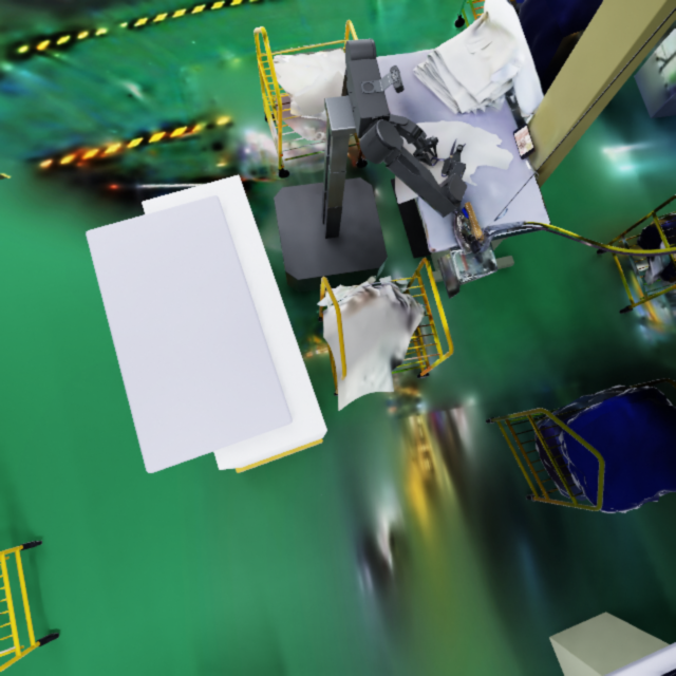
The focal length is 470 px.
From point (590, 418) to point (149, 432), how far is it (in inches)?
76.69

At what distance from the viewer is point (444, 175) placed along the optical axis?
2.304 m

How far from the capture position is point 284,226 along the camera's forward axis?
9.193ft

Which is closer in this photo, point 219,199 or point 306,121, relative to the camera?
point 219,199

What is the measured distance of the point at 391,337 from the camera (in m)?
2.292

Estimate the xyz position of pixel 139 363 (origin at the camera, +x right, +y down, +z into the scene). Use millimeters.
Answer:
(-841, 110, 2011)

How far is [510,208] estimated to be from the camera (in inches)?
90.46

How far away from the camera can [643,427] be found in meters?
2.147

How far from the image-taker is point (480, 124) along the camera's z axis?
2.409 meters

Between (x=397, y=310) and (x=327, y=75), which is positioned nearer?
(x=397, y=310)

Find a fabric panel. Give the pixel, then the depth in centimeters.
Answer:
[471,67], 237.3 centimeters

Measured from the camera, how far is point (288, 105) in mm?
2937

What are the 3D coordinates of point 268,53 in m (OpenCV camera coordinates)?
(-0.341, -1.404, 2.335)

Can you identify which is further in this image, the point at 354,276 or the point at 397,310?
the point at 354,276

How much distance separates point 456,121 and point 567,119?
540 millimetres

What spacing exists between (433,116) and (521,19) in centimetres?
104.4

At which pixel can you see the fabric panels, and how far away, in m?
[465,98], 2.382 m

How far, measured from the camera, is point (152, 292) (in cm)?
209.2

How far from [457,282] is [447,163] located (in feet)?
1.858
